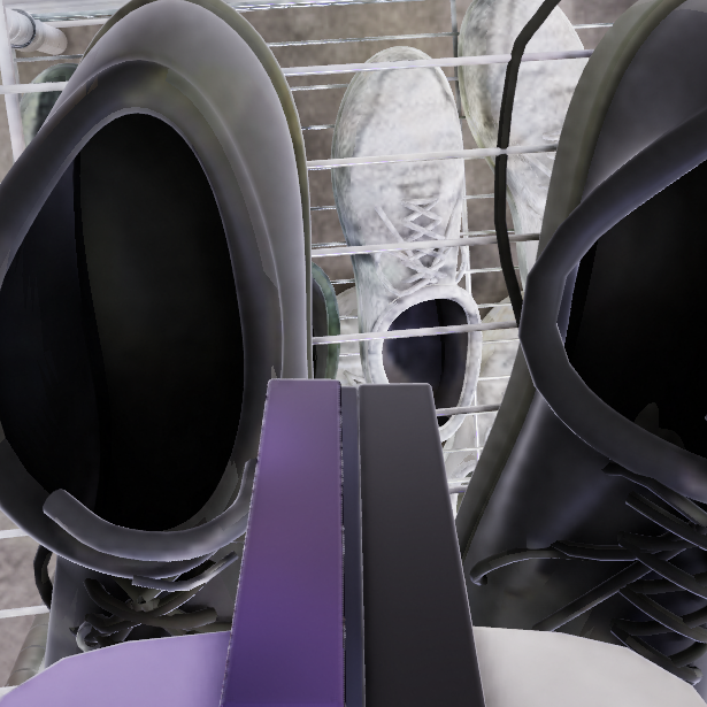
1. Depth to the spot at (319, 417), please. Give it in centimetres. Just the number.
7
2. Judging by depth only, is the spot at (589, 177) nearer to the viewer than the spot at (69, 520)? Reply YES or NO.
NO.
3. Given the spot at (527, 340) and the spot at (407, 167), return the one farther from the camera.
spot at (407, 167)
